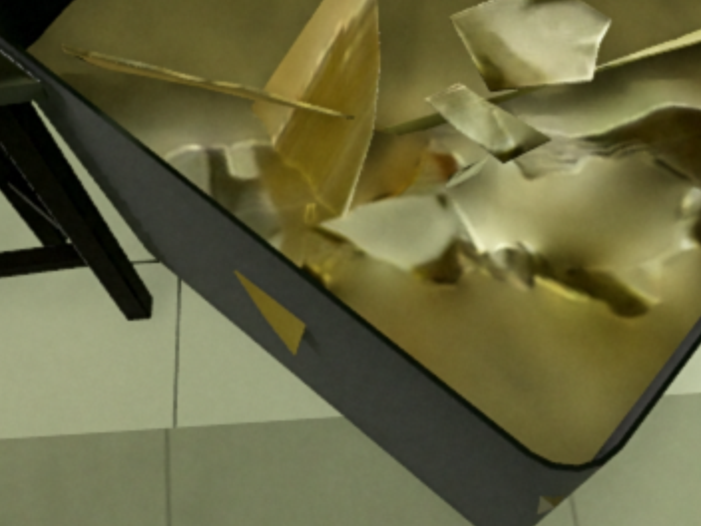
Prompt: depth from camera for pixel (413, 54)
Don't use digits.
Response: eight hundred twenty-six millimetres

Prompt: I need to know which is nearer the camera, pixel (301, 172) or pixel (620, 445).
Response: pixel (620, 445)

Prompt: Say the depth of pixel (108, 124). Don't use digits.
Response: six hundred ninety-five millimetres

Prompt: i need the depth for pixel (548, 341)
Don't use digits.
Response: seven hundred fourteen millimetres

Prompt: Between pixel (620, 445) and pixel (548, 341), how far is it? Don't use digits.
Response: one hundred forty-seven millimetres

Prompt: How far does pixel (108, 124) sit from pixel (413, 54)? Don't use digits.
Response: two hundred sixty-nine millimetres

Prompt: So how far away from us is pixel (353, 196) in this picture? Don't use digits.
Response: seven hundred sixty-five millimetres

